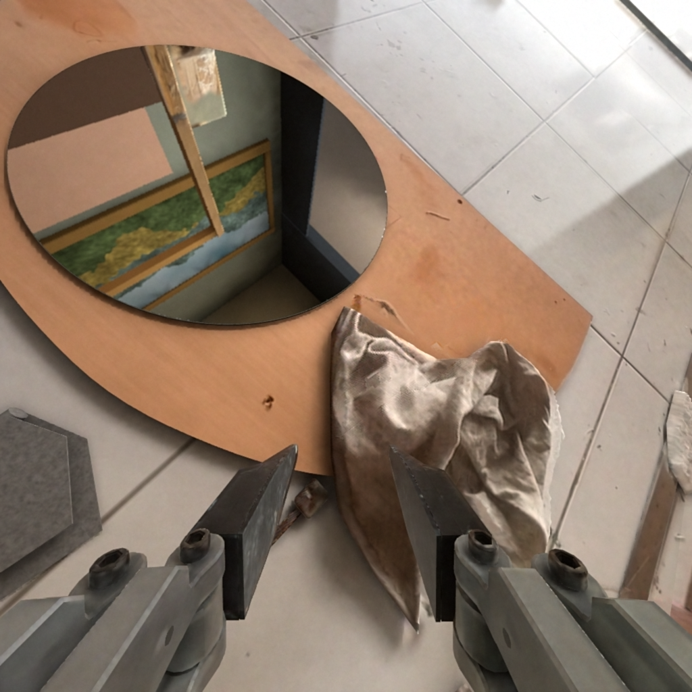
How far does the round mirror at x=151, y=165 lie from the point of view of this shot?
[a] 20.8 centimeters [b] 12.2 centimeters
[a]
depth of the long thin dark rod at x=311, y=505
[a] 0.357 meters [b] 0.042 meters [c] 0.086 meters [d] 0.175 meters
[d]
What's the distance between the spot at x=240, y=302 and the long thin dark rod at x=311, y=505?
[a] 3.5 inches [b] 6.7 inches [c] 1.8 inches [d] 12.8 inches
[b]
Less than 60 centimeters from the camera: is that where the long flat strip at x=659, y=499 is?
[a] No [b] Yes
[b]
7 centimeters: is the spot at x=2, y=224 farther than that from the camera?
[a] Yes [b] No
[a]
